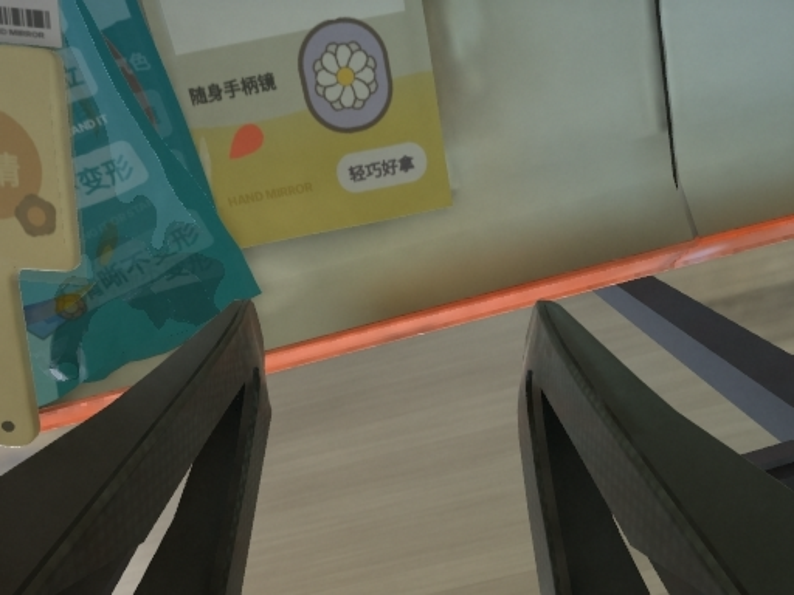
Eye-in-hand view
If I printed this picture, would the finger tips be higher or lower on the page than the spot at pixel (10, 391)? higher
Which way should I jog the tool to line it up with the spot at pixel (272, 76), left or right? left
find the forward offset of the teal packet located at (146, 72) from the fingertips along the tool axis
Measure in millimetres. 171 millimetres
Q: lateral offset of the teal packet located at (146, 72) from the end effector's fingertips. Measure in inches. left: 4.2 inches
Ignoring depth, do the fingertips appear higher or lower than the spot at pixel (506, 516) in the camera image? higher
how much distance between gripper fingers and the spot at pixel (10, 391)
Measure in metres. 0.240 metres
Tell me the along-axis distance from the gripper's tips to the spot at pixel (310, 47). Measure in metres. 0.179 metres
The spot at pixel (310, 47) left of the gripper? yes
